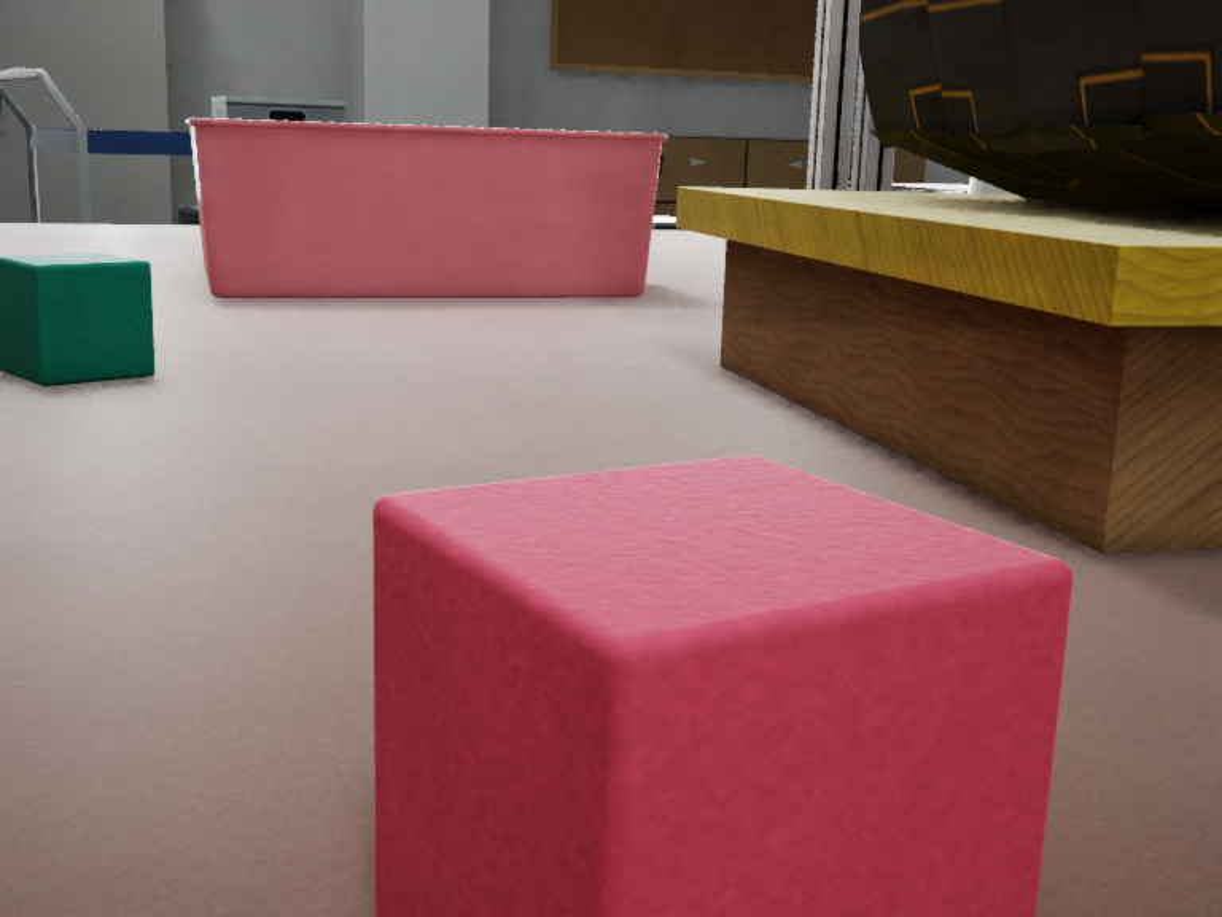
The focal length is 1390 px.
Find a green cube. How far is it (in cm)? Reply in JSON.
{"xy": [61, 331], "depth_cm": 57.3}
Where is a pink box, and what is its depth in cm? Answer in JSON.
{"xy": [414, 188], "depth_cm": 90.3}
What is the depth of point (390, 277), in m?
0.915
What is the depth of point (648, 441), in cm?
51.1
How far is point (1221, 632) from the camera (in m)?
0.325
